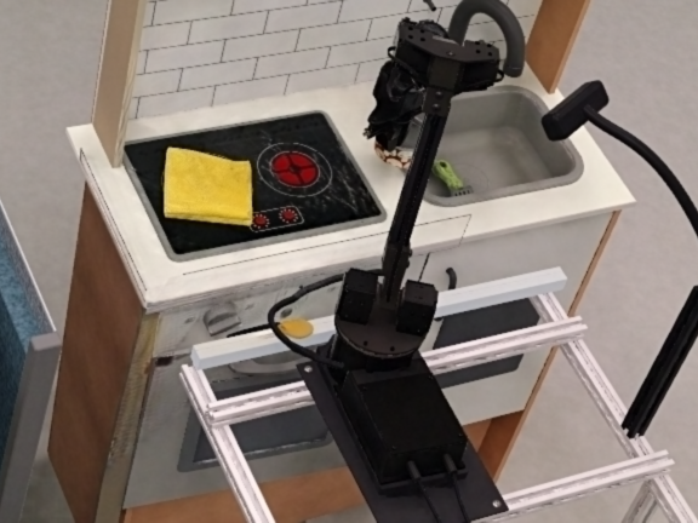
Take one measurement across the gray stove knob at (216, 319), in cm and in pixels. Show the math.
Actual span ≈ 4.0 cm
Opposite edges: (205, 325), (237, 311)
Span in pixels = √((237 − 205)² + (325 − 311)²) = 35 px
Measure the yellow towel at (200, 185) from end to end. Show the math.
Actual span ≈ 10.4 cm
Opposite edges: (164, 182), (252, 190)
Span in pixels = √((252 − 164)² + (190 − 182)²) = 88 px
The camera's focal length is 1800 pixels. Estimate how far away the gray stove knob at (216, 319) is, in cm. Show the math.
Distance from the camera = focal length × actual span ÷ span in pixels = 1800 × 4.0 ÷ 35 = 205.7 cm
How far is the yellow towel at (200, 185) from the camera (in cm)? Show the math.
Distance from the camera = focal length × actual span ÷ span in pixels = 1800 × 10.4 ÷ 88 = 212.7 cm
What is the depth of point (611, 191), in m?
2.27
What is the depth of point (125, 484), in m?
2.28
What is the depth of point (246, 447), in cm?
231.0
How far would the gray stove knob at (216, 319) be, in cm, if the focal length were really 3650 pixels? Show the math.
Distance from the camera = focal length × actual span ÷ span in pixels = 3650 × 4.0 ÷ 35 = 417.1 cm
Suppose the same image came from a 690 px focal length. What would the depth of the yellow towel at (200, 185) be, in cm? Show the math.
Distance from the camera = focal length × actual span ÷ span in pixels = 690 × 10.4 ÷ 88 = 81.5 cm
